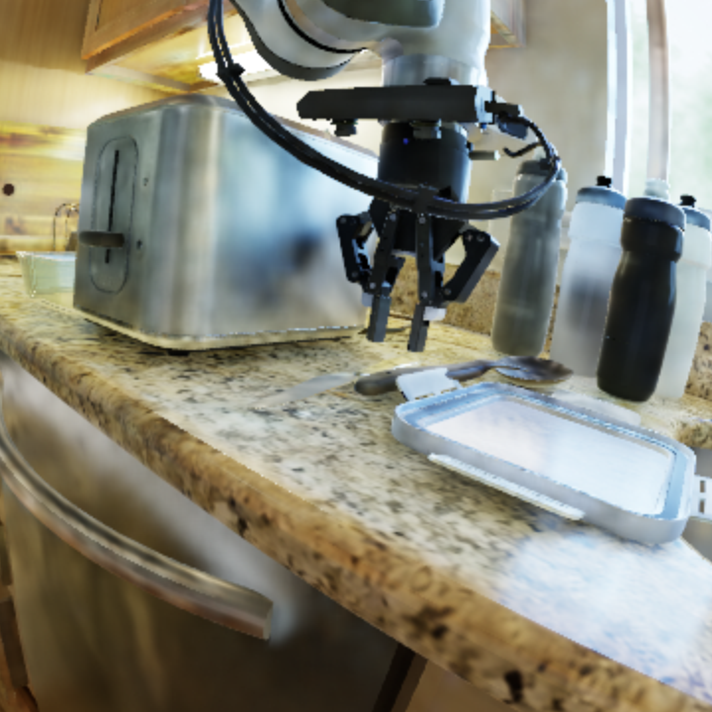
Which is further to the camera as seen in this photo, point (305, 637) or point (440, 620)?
point (305, 637)

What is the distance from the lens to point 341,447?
0.851 feet

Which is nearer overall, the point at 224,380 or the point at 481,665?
the point at 481,665

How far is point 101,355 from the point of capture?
352mm

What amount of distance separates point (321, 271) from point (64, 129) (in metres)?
0.944

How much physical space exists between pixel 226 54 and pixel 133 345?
0.792ft

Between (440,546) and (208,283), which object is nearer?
(440,546)

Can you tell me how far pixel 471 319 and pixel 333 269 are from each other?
40.7 centimetres

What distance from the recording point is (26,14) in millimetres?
853

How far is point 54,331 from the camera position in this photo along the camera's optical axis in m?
0.401

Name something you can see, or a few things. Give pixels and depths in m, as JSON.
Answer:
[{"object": "clear lid", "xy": [588, 471], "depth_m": 0.270}, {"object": "dinner knife", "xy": [327, 382], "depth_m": 0.362}, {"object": "dark serving spoon", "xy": [527, 364], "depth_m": 0.510}, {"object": "black water bottle", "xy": [653, 238], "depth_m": 0.459}]

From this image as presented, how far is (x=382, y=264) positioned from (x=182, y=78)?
107.3cm

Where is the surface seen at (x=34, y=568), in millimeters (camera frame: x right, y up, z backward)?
(-394, -270, -532)

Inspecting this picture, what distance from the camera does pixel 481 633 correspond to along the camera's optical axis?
0.144 meters

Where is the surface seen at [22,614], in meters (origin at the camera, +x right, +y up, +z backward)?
(-0.489, -0.397, -0.612)

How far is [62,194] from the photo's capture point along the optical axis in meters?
1.028

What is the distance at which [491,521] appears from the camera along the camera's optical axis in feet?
0.678

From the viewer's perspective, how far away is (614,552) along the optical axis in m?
0.192
